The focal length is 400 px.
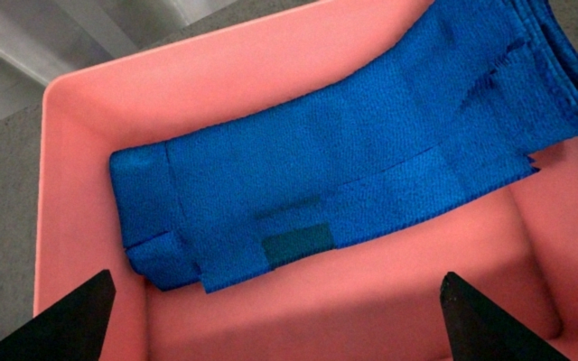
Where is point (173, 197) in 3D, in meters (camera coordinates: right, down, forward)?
(-0.088, 0.013, 0.307)

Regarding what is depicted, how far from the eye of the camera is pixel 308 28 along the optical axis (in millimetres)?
270

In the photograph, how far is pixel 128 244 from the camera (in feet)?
0.975

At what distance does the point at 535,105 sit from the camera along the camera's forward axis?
199mm

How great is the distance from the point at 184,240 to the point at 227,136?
0.278ft

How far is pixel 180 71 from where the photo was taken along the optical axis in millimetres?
287

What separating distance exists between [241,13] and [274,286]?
0.263m

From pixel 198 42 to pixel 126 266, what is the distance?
6.84 inches

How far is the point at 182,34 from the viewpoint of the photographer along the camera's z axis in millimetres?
399

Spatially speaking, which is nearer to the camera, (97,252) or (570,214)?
(570,214)

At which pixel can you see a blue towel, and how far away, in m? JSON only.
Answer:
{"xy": [395, 123], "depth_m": 0.282}

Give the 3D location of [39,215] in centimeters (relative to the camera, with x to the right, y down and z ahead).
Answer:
(-15.0, 2.1, 24.0)

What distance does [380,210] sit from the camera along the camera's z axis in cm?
28.2

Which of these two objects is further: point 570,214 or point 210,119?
point 210,119

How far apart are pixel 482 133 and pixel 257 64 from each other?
0.159 m

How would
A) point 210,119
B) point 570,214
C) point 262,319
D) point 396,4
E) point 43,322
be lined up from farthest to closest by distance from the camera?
point 210,119, point 262,319, point 396,4, point 570,214, point 43,322

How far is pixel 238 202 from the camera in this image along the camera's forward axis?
0.981ft

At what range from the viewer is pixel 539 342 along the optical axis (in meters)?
0.076
